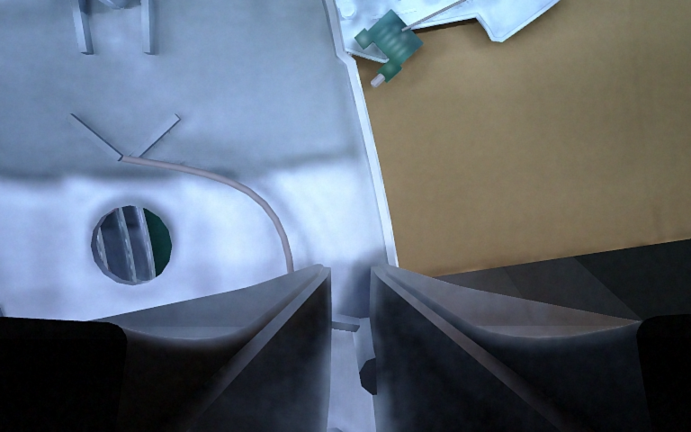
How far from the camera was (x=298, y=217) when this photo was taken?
106 mm

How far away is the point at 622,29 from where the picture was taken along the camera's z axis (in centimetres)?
26.8

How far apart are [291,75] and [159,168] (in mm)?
28

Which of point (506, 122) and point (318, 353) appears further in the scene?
point (506, 122)

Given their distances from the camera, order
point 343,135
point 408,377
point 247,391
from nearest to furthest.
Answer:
point 247,391, point 408,377, point 343,135

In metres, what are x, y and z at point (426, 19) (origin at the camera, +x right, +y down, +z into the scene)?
(0.033, -0.080, 0.259)

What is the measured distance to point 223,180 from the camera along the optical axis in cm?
10.4

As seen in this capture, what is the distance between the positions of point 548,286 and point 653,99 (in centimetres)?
44.7

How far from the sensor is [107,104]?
0.106 meters

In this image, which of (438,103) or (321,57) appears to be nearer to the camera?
(321,57)

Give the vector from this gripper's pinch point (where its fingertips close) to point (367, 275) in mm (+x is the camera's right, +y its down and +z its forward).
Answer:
(3, -2, 3)

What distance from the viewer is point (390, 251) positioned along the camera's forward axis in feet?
0.322

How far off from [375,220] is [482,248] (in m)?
0.200

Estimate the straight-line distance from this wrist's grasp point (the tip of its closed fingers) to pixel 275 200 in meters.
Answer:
0.020

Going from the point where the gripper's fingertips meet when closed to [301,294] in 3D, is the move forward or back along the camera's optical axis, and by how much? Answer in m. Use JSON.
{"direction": "back", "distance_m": 0.042}

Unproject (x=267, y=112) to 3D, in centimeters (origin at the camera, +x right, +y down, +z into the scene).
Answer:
(-1.3, -1.7, 10.4)

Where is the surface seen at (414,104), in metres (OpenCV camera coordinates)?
(0.030, -0.049, 0.280)

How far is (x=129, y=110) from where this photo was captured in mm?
106

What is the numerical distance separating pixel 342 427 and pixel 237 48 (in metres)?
0.065

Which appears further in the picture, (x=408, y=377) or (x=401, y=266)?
(x=401, y=266)

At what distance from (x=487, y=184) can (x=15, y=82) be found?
21.5cm

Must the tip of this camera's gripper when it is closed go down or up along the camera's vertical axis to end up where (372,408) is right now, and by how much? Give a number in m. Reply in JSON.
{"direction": "down", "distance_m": 0.020}

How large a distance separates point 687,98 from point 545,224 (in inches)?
3.13

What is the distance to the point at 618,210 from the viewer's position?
11.15 inches

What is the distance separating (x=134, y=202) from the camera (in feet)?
0.357

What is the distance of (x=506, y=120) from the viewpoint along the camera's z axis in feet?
0.914

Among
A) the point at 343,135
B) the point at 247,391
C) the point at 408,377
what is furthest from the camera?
the point at 343,135
